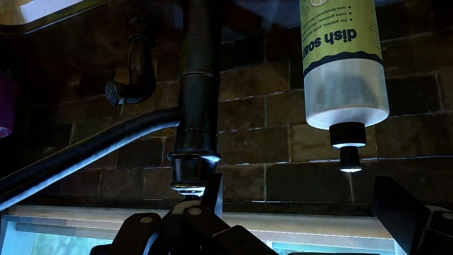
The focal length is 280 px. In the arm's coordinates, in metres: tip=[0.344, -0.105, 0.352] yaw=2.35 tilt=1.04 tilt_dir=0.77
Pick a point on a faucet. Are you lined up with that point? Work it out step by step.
Faucet: at (192, 137)
Spot straight below the gripper: above the picture
Gap right in the picture ≈ -0.081 m
Gap up in the picture ≈ -0.101 m
Picture right, in the arm's axes = (cos(yaw), sin(yaw)) = (cos(2.35), sin(2.35)) = (-0.703, 0.711)
Picture up, in the arm's axes = (-sin(yaw), cos(yaw)) = (-0.711, -0.703)
Move = gap right * picture right + gap up * picture up = -0.081 * (-0.703, 0.711) + (-0.101) * (-0.711, -0.703) = (0.129, 0.013) m
Target = tip + move = (0.344, -0.105) + (0.129, 0.013) = (0.473, -0.092) m
Distance to move = sqrt(0.129^2 + 0.013^2) = 0.130 m
Lined up (within 0.02 m)? 0.130 >= 0.02, so no
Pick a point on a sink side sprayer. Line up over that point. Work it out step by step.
Sink side sprayer: at (142, 86)
Spot straight below the gripper: above the picture
Gap right in the picture ≈ -0.160 m
Gap up in the picture ≈ -0.149 m
Picture right, in the arm's axes = (cos(yaw), sin(yaw)) = (cos(2.35), sin(2.35)) = (-0.703, 0.711)
Picture up, in the arm's axes = (-sin(yaw), cos(yaw)) = (-0.711, -0.703)
Move = gap right * picture right + gap up * picture up = -0.160 * (-0.703, 0.711) + (-0.149) * (-0.711, -0.703) = (0.218, -0.009) m
Target = tip + move = (0.344, -0.105) + (0.218, -0.009) = (0.562, -0.114) m
Distance to move = sqrt(0.218^2 + (-0.009)^2) = 0.218 m
Lined up already (within 0.02 m)? 0.218 >= 0.02, so no
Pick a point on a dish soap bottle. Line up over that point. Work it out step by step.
Dish soap bottle: at (347, 68)
Spot straight below the gripper: above the picture
Gap right in the picture ≈ 0.047 m
Gap up in the picture ≈ -0.019 m
Picture right, in the arm's axes = (cos(yaw), sin(yaw)) = (cos(2.35), sin(2.35)) = (-0.703, 0.711)
Picture up, in the arm's axes = (-sin(yaw), cos(yaw)) = (-0.711, -0.703)
Move = gap right * picture right + gap up * picture up = 0.047 * (-0.703, 0.711) + (-0.019) * (-0.711, -0.703) = (-0.020, 0.047) m
Target = tip + move = (0.344, -0.105) + (-0.020, 0.047) = (0.324, -0.058) m
Distance to move = sqrt((-0.020)^2 + 0.047^2) = 0.051 m
Lined up already (within 0.02 m)? 0.051 >= 0.02, so no
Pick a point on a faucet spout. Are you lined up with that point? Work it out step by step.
Faucet spout: at (36, 171)
Spot straight below the gripper: above the picture
Gap right in the picture ≈ -0.191 m
Gap up in the picture ≈ -0.037 m
Picture right, in the arm's axes = (cos(yaw), sin(yaw)) = (cos(2.35), sin(2.35)) = (-0.703, 0.711)
Picture up, in the arm's axes = (-sin(yaw), cos(yaw)) = (-0.711, -0.703)
Move = gap right * picture right + gap up * picture up = -0.191 * (-0.703, 0.711) + (-0.037) * (-0.711, -0.703) = (0.161, -0.110) m
Target = tip + move = (0.344, -0.105) + (0.161, -0.110) = (0.505, -0.215) m
Distance to move = sqrt(0.161^2 + (-0.110)^2) = 0.195 m
Lined up (within 0.02 m)? 0.195 >= 0.02, so no
